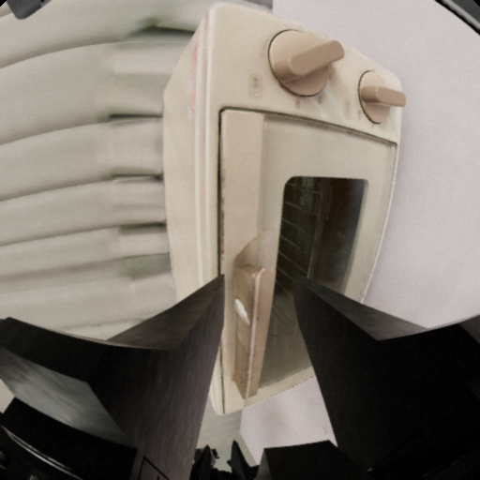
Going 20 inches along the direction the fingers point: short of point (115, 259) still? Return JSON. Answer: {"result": false}
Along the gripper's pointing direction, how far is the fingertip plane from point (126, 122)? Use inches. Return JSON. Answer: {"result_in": 10.8}
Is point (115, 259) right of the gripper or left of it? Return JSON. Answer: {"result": "left"}
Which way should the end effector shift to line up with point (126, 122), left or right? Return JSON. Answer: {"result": "left"}
